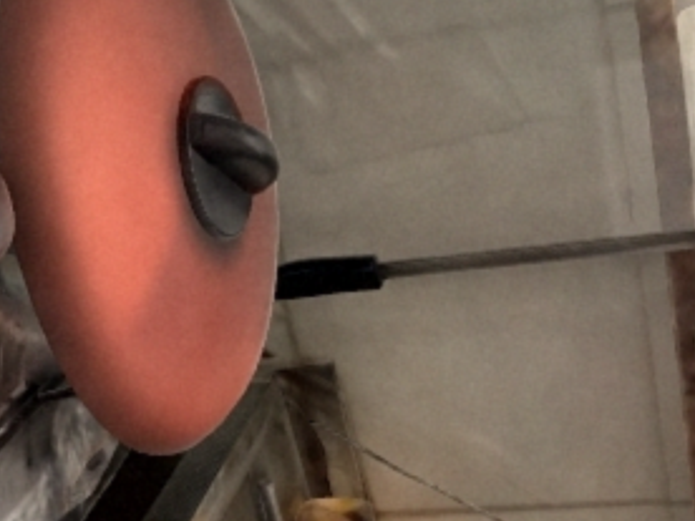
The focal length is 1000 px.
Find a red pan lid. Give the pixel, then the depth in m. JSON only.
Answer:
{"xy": [96, 28], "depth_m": 0.326}

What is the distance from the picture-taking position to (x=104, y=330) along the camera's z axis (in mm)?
321

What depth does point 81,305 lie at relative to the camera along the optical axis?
311 millimetres

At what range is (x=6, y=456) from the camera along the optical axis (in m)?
0.39

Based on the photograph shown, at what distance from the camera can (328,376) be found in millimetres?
649

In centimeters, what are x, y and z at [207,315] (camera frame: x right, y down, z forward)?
(-5.5, 2.2, 38.7)

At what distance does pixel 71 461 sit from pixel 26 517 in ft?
0.15

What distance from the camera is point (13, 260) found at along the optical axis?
0.42 meters

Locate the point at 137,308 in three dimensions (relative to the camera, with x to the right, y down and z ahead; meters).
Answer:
(-0.072, 0.016, 0.337)

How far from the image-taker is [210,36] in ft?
1.36

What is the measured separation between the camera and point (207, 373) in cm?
39.1

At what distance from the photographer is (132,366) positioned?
1.104 ft
